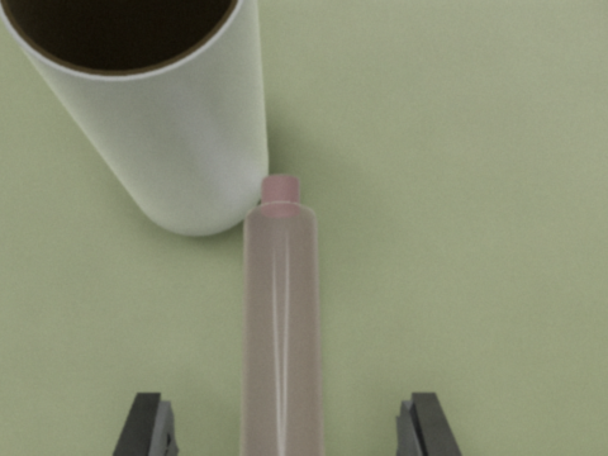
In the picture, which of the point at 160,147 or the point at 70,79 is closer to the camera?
the point at 70,79

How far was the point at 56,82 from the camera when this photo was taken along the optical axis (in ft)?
0.363

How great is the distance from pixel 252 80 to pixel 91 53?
43 millimetres

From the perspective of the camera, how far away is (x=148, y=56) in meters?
0.173

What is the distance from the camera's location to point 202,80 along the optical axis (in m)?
0.112

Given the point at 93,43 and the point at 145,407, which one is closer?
the point at 145,407

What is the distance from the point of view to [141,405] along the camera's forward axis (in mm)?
127

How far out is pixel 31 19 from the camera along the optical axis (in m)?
0.120

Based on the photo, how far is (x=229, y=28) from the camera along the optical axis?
10.6 cm

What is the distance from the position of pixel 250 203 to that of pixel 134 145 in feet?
0.220

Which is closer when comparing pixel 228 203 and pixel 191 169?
pixel 191 169

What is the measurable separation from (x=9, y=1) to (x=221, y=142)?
0.154ft

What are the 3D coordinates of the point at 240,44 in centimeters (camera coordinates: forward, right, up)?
(11.5, -1.0, 3.0)

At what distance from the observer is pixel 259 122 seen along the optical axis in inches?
6.14

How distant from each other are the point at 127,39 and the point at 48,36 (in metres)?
0.034

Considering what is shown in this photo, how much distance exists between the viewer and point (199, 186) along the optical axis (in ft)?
0.517

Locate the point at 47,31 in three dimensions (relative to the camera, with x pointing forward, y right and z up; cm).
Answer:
(12.9, -4.7, 3.6)
